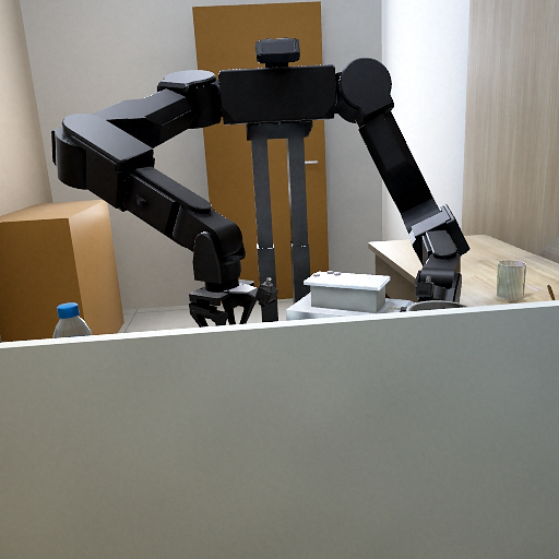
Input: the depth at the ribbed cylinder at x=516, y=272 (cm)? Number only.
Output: 136.8
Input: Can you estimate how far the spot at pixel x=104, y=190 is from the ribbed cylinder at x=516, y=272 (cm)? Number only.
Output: 102.7
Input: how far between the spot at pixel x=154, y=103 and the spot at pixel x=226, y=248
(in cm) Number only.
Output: 43.7
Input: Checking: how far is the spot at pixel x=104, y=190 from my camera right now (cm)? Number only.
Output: 91.5
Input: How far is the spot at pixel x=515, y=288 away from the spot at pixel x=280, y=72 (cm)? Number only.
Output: 80.5
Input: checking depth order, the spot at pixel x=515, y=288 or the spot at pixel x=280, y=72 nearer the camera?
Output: spot at pixel x=280, y=72
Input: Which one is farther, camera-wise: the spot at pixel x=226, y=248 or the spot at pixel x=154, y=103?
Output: spot at pixel x=154, y=103
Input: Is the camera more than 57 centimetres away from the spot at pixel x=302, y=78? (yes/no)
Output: yes
